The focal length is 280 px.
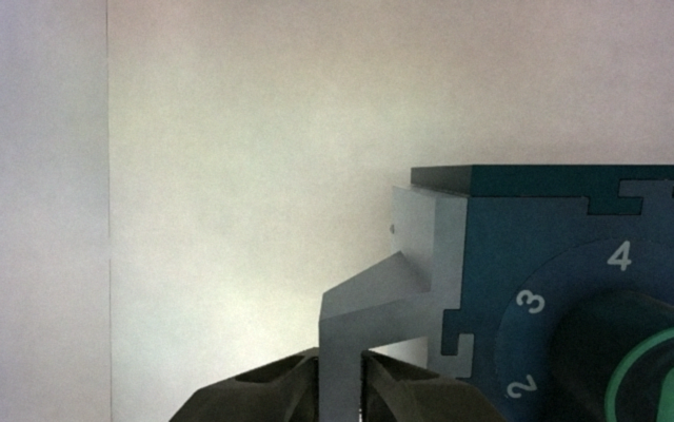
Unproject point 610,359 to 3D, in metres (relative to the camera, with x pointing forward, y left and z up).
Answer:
(0.073, -0.072, -0.039)

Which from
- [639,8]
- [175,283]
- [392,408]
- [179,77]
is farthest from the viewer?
[175,283]

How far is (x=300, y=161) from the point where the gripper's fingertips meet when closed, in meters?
0.181

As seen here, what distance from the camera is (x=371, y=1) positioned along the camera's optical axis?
0.225 m

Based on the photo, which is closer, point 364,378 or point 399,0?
point 364,378

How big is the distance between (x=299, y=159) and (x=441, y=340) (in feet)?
0.668

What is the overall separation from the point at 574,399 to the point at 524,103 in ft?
0.640

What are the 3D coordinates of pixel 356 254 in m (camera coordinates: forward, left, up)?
(0.259, -0.018, -0.041)

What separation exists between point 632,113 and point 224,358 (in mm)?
429

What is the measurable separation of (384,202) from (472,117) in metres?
0.095

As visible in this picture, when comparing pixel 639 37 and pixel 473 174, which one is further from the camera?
pixel 639 37

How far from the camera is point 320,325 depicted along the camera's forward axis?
9.3 cm

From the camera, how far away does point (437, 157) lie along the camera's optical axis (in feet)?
0.747

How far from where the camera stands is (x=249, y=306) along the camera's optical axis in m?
0.300

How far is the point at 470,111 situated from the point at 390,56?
3.09 inches

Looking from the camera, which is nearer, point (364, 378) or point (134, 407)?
point (364, 378)

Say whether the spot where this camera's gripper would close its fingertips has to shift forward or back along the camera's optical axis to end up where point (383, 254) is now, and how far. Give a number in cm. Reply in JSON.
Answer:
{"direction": "forward", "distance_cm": 12.8}

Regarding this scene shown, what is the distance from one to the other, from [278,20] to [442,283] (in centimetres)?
26.5

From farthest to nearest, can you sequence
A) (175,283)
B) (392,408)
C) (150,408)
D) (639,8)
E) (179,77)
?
1. (150,408)
2. (175,283)
3. (179,77)
4. (639,8)
5. (392,408)

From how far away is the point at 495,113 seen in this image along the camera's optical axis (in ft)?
0.696

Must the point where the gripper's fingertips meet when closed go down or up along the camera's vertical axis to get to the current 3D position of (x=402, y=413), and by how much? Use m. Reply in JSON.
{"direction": "up", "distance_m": 0.020}

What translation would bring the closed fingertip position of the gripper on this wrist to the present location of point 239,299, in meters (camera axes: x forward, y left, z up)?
(0.179, 0.108, -0.030)

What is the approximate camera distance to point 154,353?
1.150 ft

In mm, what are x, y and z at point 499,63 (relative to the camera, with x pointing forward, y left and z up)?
(207, -122, 110)

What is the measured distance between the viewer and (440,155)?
0.227 m

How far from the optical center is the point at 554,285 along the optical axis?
9.0 cm

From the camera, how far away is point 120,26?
29.6 cm
